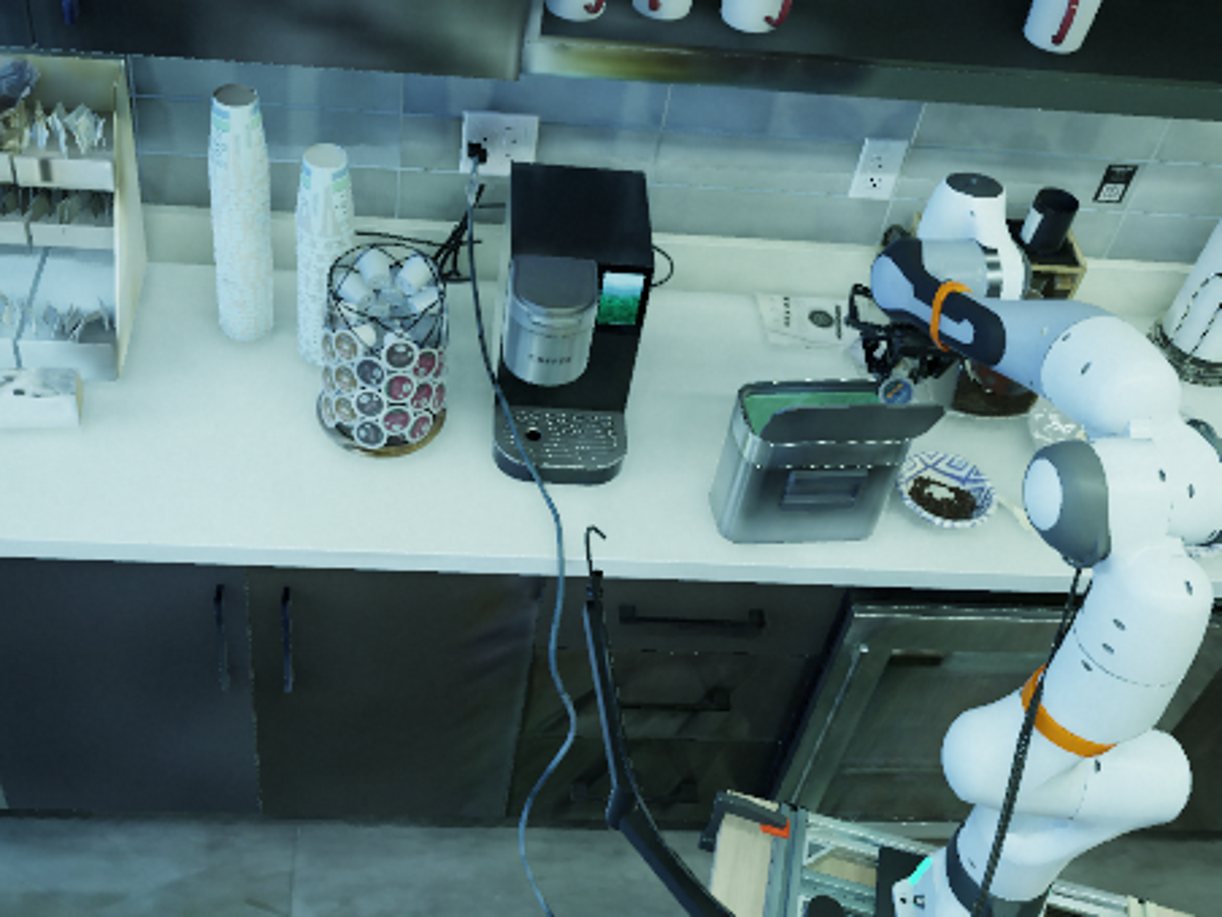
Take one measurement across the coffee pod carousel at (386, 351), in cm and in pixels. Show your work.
Real size ≈ 17.6 cm
Endpoints: (322, 349), (445, 353)
Apparent size = √((445 − 322)² + (353 − 349)²) = 123 px
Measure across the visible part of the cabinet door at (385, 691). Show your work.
Real size ≈ 42.2 cm
Endpoints: (254, 689), (523, 694)
Apparent size = √((523 − 254)² + (694 − 689)²) = 269 px
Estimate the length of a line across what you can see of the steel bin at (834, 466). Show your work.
Real size ≈ 23.9 cm
Endpoints: (827, 379), (827, 541)
Apparent size = 541 − 379 = 162 px
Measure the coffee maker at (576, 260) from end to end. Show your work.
Real size ≈ 35.9 cm
Endpoints: (562, 408), (586, 168)
Apparent size = √((586 − 562)² + (408 − 168)²) = 241 px
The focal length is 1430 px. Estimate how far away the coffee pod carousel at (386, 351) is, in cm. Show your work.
Depth = focal length × real size ÷ apparent size = 1430 × 17.6 ÷ 123 = 204.6 cm
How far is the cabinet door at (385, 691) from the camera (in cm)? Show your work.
Depth = focal length × real size ÷ apparent size = 1430 × 42.2 ÷ 269 = 224.3 cm
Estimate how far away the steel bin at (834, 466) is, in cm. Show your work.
Depth = focal length × real size ÷ apparent size = 1430 × 23.9 ÷ 162 = 211.0 cm
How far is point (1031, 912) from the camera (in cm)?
162.4
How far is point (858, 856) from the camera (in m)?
1.826
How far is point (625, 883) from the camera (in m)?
2.596
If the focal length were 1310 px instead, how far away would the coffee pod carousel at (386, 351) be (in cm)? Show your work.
Depth = focal length × real size ÷ apparent size = 1310 × 17.6 ÷ 123 = 187.4 cm
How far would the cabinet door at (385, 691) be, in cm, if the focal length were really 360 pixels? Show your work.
Depth = focal length × real size ÷ apparent size = 360 × 42.2 ÷ 269 = 56.5 cm
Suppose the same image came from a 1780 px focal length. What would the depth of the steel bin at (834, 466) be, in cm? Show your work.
Depth = focal length × real size ÷ apparent size = 1780 × 23.9 ÷ 162 = 262.6 cm
